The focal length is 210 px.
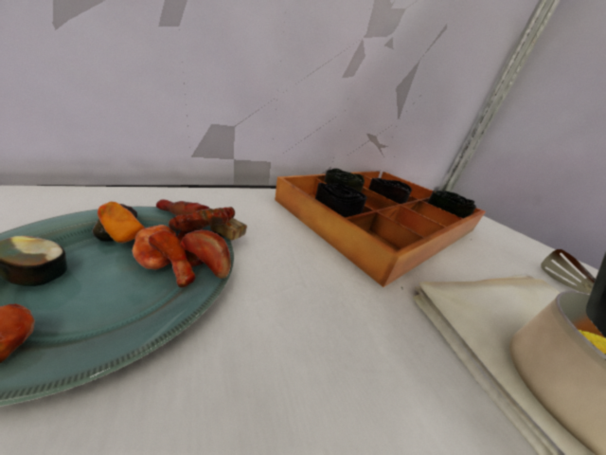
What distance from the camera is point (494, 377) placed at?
0.592 feet

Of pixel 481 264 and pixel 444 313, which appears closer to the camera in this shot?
pixel 444 313

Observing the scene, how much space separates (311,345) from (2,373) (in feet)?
0.622

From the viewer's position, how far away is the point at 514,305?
256 millimetres

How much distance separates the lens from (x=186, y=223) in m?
0.229

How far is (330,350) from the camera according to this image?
186 millimetres

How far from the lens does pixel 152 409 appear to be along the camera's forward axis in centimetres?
13.4

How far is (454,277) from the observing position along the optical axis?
311mm

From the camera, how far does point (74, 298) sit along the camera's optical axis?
0.180 m

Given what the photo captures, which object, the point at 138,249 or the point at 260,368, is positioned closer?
the point at 260,368

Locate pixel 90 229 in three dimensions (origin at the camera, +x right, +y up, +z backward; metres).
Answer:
(-0.242, -0.003, -0.244)

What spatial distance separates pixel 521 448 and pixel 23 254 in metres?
0.400

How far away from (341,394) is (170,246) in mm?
196

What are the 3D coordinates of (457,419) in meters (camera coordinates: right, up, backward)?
(0.114, -0.142, -0.158)

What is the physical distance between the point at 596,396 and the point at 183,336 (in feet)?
0.959

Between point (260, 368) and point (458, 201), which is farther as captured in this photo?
point (458, 201)

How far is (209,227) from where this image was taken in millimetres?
274
